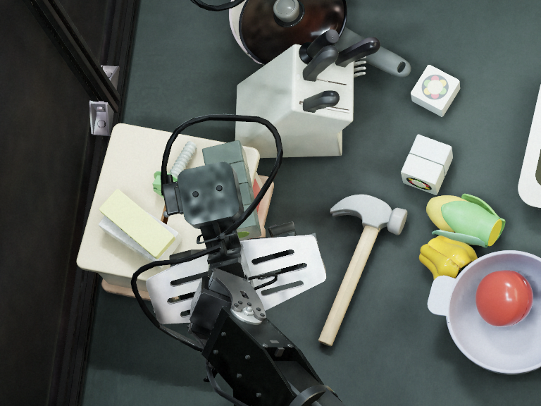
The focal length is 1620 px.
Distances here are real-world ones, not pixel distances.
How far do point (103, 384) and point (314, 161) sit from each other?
12.39 inches

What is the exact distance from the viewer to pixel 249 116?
1.34m

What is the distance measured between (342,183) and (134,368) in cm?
28.4

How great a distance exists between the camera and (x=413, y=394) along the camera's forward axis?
1587mm

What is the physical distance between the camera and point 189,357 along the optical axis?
163.1cm

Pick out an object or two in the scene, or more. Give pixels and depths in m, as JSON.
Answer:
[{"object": "toy tomato", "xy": [501, 308], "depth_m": 1.547}, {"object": "yellow block", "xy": [120, 206], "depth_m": 1.536}, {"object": "frying pan", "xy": [394, 63], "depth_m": 1.651}, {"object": "toy hammer", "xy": [372, 220], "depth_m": 1.618}, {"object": "white block", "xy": [420, 176], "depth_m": 1.611}, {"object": "toy corn", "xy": [476, 219], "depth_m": 1.586}]

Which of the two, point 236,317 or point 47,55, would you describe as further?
point 47,55

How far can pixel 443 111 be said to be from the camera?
1.65 meters

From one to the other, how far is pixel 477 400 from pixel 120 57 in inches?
20.48

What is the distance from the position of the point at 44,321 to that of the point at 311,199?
0.30m

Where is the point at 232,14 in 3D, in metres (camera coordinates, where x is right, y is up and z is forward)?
(-0.040, 0.198, 1.701)

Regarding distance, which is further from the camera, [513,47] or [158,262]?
[513,47]

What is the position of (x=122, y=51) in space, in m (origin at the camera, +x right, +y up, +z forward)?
(-0.158, 0.161, 1.719)

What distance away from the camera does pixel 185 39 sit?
68.24 inches

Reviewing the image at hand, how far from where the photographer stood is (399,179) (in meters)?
1.65

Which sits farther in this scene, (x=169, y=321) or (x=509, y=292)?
(x=509, y=292)

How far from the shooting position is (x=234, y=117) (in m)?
1.34

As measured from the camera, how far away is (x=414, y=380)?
159.1 cm
